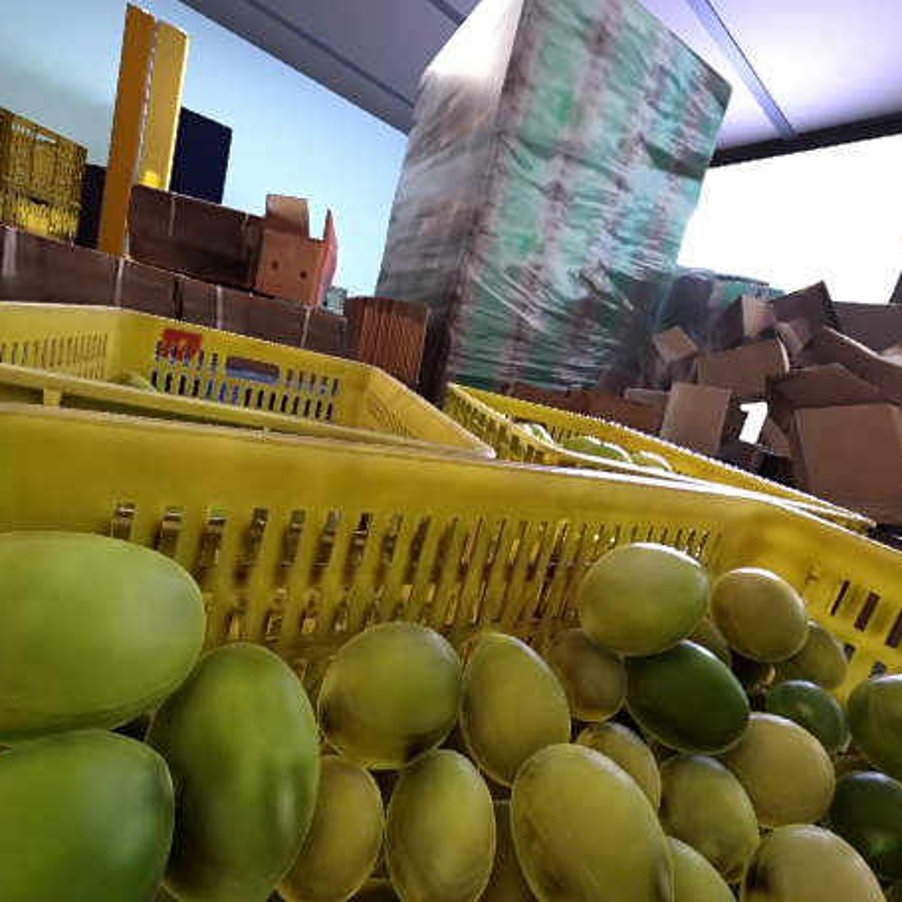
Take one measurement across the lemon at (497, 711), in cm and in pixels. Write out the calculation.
Real span: about 5.1 cm
Endpoints: (463, 739), (550, 671)
Span in pixels = sqrt((550 - 463)^2 + (739 - 671)^2) = 110 px
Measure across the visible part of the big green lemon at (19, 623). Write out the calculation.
Real span: about 5.3 cm
Endpoints: (4, 533), (39, 737)
Span in pixels = sqrt((39 - 4)^2 + (737 - 533)^2) = 207 px
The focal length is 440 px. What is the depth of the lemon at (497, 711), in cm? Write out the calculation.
Depth = focal length * real span / span in pixels = 440 * 5.1 / 110 = 20.4 cm
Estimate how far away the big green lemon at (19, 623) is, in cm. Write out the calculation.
Depth = focal length * real span / span in pixels = 440 * 5.3 / 207 = 11.3 cm
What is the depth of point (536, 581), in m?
0.269
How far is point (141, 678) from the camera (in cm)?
12.6
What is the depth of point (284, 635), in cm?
20.4
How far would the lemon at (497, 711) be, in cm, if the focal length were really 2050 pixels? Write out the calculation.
Depth = focal length * real span / span in pixels = 2050 * 5.1 / 110 = 95.0 cm
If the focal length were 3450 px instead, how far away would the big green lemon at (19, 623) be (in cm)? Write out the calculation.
Depth = focal length * real span / span in pixels = 3450 * 5.3 / 207 = 88.3 cm
